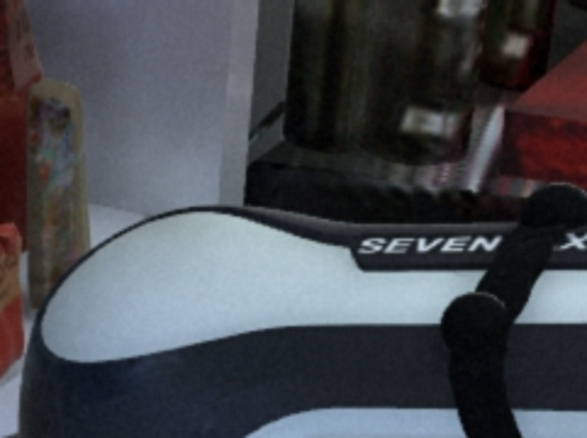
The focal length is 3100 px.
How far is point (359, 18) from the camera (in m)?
1.802
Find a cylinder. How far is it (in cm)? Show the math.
Position in the image: (437, 108)
Edge pixels: (367, 74), (477, 86)
Size in the image = sqrt((477 - 367)^2 + (86 - 74)^2) = 111 px
True size: about 6.4 cm
Distance from the camera = focal length * true size / size in the image = 3100 * 6.4 / 111 = 178.7 cm
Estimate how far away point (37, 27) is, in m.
1.660
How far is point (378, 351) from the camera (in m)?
0.770
